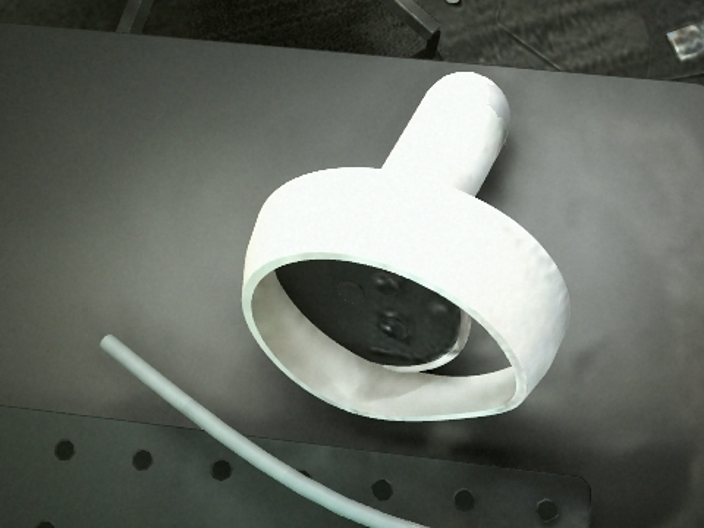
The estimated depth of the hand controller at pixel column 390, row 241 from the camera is 25.9cm.
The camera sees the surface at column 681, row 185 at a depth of 36.2cm.
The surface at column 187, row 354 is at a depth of 35.3cm.
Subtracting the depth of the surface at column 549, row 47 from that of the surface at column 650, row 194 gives -90.3cm.
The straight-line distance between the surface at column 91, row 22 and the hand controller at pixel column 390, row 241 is 116.8cm.
